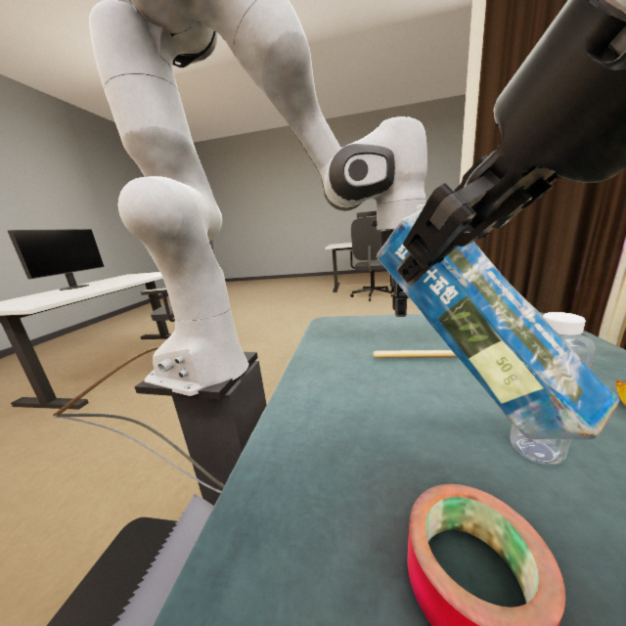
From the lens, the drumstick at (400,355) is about 582 mm away.
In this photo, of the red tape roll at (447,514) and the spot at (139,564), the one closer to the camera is the red tape roll at (447,514).
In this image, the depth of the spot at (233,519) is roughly 286 mm.
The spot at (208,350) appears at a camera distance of 518 mm.
